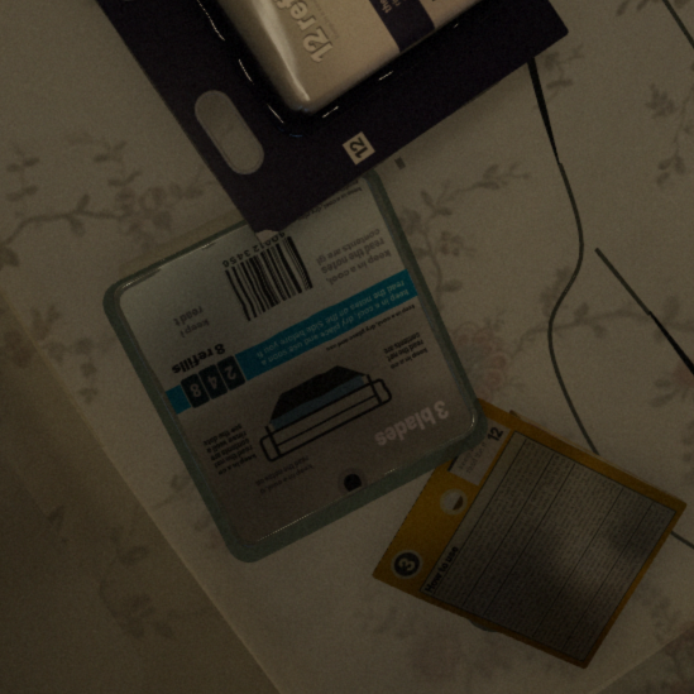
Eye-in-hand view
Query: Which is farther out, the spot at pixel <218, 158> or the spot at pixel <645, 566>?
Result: spot at pixel <645, 566>
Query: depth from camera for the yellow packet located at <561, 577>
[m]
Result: 0.520
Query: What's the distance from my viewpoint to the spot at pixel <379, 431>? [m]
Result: 0.468
